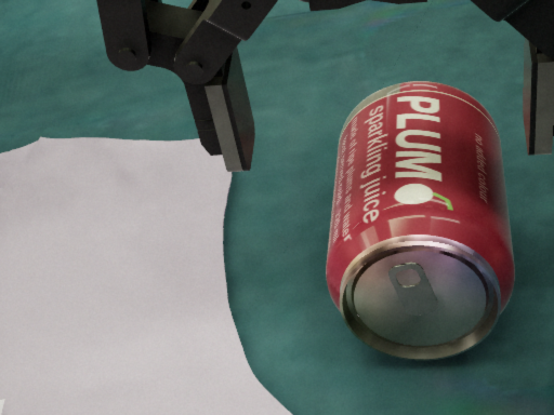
- Estimate the extra distance from the camera to the spot at pixel (155, 206) compared with the red drink can at (448, 295). Give it in centimeters.
- around 10.7 cm
- Please determine how far apart the red drink can at (448, 295) and the spot at pixel (473, 152) are. Give it in centimeters.
- around 5.2 cm
- From where this photo was taken, how far away is the spot at pixel (312, 1) (centimeters)?
- around 26.9 cm
- Range to the spot at pixel (90, 360) (centimeters)?
- around 36.0 cm
- Which one's nearer, the spot at pixel (473, 152) or the spot at pixel (37, 248)?
- the spot at pixel (473, 152)
- Camera-to-spot at pixel (183, 57) range (centimeters)?
- around 28.4 cm
- In this picture, how far from the camera is the spot at pixel (474, 114) (centimeters)?
- around 36.0 cm
